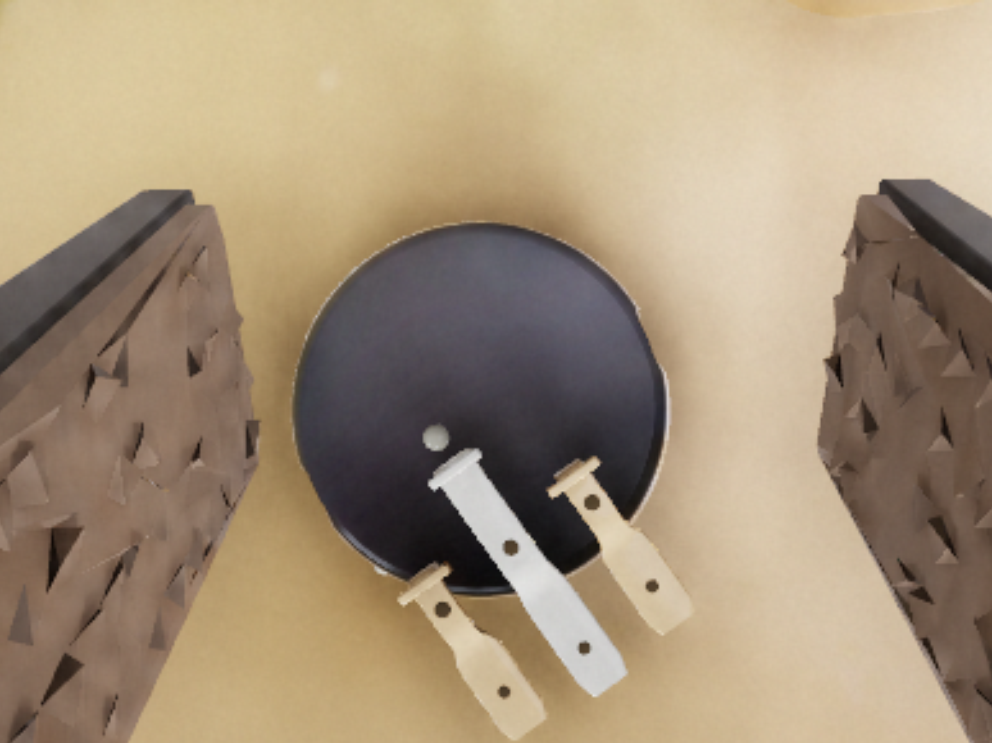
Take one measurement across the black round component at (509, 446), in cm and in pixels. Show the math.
Real size ≈ 4.6 cm
Opposite edges: (358, 264), (664, 632)
Size in pixels = √((664 − 358)² + (632 − 264)²) = 479 px
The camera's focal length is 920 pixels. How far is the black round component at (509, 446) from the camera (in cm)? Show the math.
Depth = focal length × real size / size in pixels = 920 × 4.6 / 479 = 8.8 cm
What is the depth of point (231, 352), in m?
0.078
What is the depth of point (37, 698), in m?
0.047
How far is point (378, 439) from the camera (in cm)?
8.9
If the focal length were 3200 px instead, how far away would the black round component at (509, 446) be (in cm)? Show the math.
Depth = focal length × real size / size in pixels = 3200 × 4.6 / 479 = 30.7 cm
